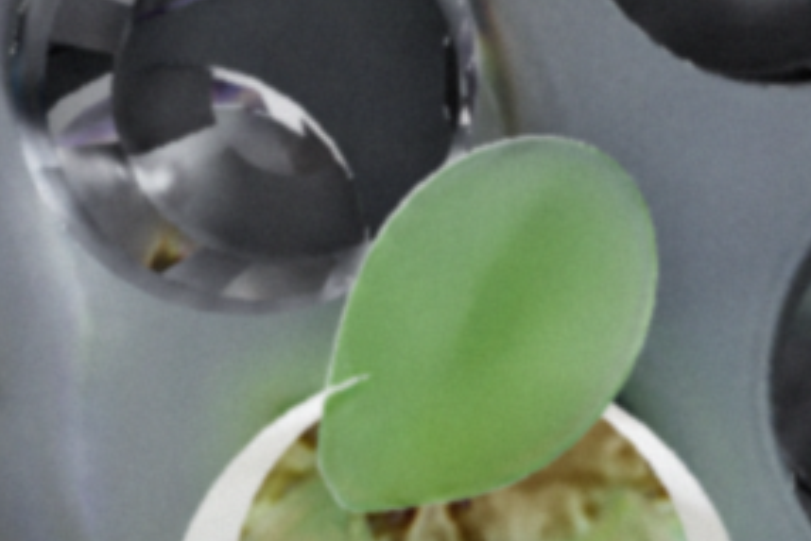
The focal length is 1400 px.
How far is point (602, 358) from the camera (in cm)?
17.2
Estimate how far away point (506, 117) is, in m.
0.21
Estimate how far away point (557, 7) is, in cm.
21.0
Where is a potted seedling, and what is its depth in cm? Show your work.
Position in the image: (469, 434)
Edge pixels: (204, 501), (708, 501)
Size in pixels = 708 - 204 = 504 px
True size: about 6.9 cm
Distance from the camera = focal length * true size / size in pixels = 1400 * 6.9 / 504 = 19.2 cm
